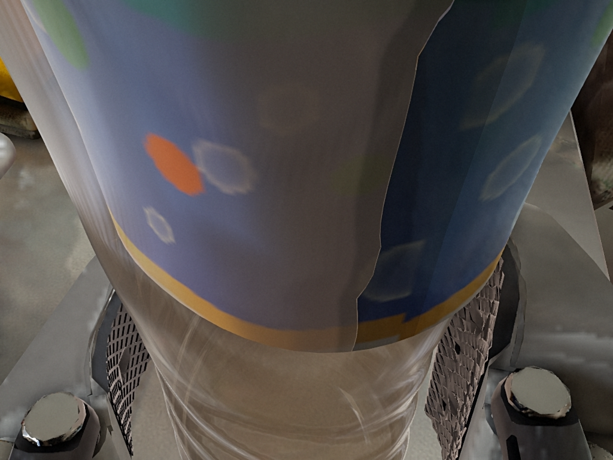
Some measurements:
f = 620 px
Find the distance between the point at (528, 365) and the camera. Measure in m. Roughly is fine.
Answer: ~0.08 meters.
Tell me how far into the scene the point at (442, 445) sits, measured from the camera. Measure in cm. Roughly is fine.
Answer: ~13 centimeters.
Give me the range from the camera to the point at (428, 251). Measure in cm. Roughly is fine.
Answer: ~6 centimeters.
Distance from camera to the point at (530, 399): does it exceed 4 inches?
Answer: Nope.
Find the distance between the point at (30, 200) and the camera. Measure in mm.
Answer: ~323 millimeters.
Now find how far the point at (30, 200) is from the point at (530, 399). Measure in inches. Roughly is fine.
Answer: ~12 inches.
